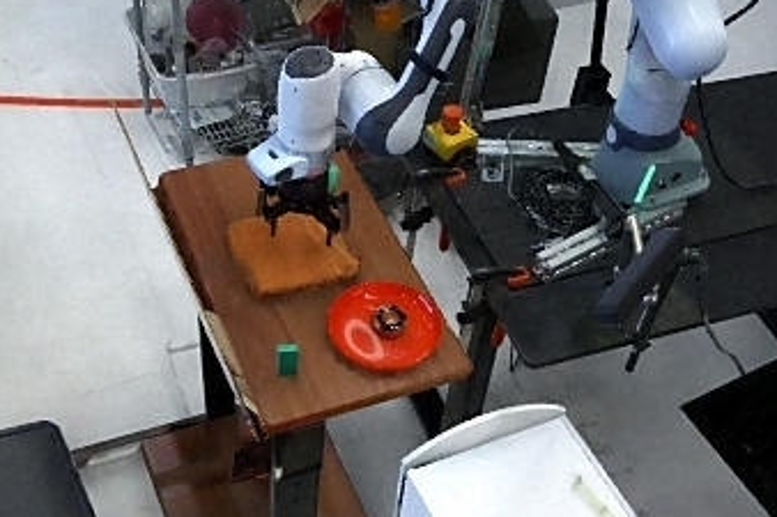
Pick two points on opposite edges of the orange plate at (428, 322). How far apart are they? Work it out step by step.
Actual size ≈ 18.7 cm
Edge pixels: (327, 325), (443, 325)
Apparent size = 443 - 327 = 116 px
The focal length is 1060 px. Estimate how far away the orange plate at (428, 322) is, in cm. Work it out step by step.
Distance = focal length * actual size / apparent size = 1060 * 18.7 / 116 = 170.9 cm
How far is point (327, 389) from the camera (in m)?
1.61
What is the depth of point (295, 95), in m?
1.48
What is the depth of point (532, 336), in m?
1.73
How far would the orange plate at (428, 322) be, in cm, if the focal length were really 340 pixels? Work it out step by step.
Distance = focal length * actual size / apparent size = 340 * 18.7 / 116 = 54.8 cm
